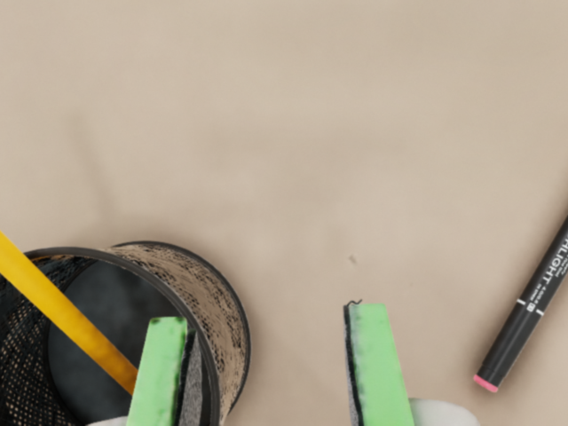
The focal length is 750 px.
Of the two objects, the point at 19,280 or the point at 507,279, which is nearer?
the point at 19,280

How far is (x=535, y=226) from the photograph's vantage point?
0.289m

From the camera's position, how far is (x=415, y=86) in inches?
11.51

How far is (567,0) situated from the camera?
0.954 feet

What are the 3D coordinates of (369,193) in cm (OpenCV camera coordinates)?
(3.3, -0.8, 29.2)

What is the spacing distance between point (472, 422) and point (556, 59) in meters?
0.205

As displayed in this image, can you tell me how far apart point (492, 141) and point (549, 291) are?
6.0 cm

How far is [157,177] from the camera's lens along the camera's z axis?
295mm

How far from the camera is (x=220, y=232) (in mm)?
294

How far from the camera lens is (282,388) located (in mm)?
292

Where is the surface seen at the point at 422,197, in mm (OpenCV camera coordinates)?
(53, -6, 291)

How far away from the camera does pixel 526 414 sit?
288 mm

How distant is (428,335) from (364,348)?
16.0cm

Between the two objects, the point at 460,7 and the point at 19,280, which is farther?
the point at 460,7

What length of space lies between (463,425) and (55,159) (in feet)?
0.718

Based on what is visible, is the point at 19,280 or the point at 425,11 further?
the point at 425,11

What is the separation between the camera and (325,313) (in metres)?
0.292
